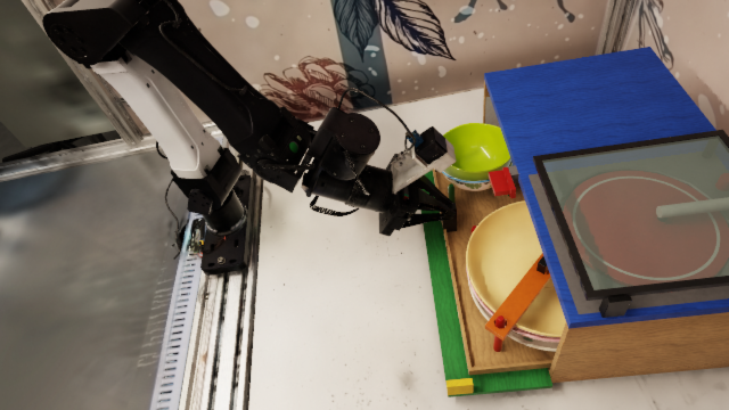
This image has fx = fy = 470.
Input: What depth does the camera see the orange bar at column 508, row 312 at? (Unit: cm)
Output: 53.3 centimeters
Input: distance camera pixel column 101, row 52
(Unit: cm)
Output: 50.6 centimeters
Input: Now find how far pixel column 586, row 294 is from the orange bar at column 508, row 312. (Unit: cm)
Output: 11.6 centimeters
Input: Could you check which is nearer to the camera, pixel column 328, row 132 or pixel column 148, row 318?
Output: Pixel column 328, row 132
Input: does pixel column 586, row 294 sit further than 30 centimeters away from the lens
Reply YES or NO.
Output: YES
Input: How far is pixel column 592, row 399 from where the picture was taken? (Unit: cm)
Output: 55.4 centimeters
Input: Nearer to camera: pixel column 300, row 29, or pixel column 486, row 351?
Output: Pixel column 486, row 351
